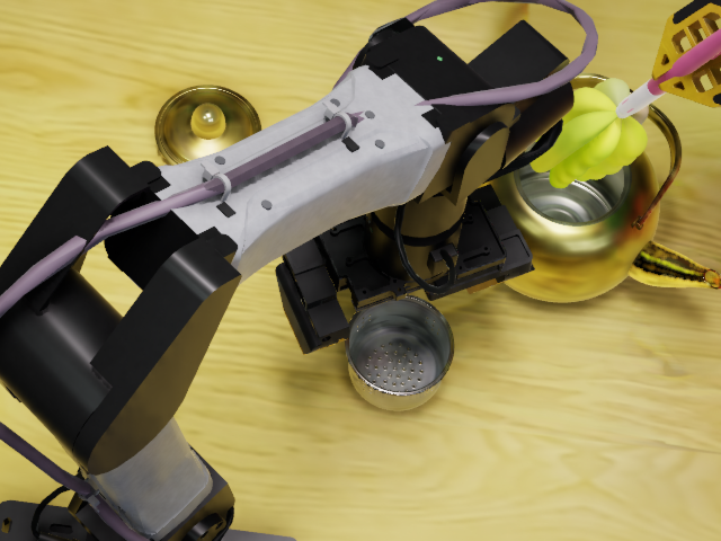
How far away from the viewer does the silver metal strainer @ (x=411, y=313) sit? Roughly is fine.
1.4 meters
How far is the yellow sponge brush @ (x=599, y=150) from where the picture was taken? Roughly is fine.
1.2 meters
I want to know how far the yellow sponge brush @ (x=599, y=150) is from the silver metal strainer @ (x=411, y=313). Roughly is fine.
0.2 meters
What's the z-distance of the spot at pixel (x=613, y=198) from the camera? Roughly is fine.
1.4 meters
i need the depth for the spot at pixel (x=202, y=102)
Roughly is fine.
1.4 meters
